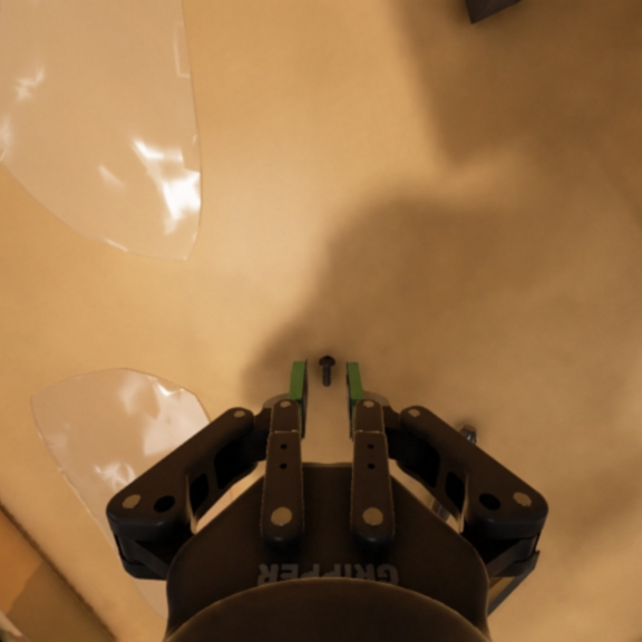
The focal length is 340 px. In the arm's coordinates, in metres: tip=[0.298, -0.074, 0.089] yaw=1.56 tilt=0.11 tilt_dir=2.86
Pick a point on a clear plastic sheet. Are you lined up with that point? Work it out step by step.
Clear plastic sheet: at (76, 77)
Spot straight below the gripper: (326, 369)
Offset right in the image ≈ -0.116 m
Offset up in the image ≈ 0.150 m
Image right, in the arm's axes = (cos(yaw), sin(yaw)) = (cos(1.56), sin(1.56)) = (0.011, 1.000)
Image up, in the arm's axes = (-sin(yaw), cos(yaw)) = (-1.000, 0.011)
Move = offset right × image right + offset up × image up = -0.116 × (0.011, 1.000) + 0.150 × (-1.000, 0.011) = (-0.151, -0.114) m
Target = tip + move = (0.298, -0.074) + (-0.151, -0.114) = (0.147, -0.188) m
Length of the move = √((-0.151)² + (-0.114)²) = 0.189 m
Lined up (within 0.02 m)? 0.189 ≥ 0.02, so no
